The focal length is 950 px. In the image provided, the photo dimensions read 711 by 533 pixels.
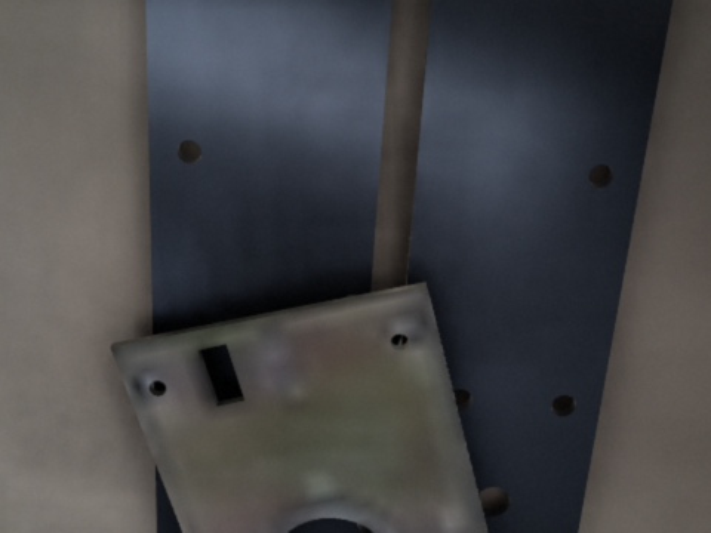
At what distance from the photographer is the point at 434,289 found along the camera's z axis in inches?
5.83

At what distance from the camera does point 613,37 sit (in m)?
0.134

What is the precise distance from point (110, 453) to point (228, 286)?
0.041 m

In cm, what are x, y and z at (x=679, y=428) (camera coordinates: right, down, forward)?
(5.5, 2.8, 16.2)

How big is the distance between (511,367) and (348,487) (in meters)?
0.033

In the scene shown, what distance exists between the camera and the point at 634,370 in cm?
15.8

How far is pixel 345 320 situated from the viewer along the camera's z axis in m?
0.144

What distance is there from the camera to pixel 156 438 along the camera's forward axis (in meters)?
0.152

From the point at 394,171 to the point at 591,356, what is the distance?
4.3cm

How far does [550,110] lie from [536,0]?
0.62 inches

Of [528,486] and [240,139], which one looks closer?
[240,139]

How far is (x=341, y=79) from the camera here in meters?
0.136

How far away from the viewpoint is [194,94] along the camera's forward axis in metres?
0.137

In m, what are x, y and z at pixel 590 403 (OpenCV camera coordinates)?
(0.038, 0.022, 0.155)

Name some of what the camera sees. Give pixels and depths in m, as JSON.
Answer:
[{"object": "metal plate", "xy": [328, 387], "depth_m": 0.149}]

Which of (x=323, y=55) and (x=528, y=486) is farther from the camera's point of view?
(x=528, y=486)

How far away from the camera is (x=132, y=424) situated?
6.39 inches
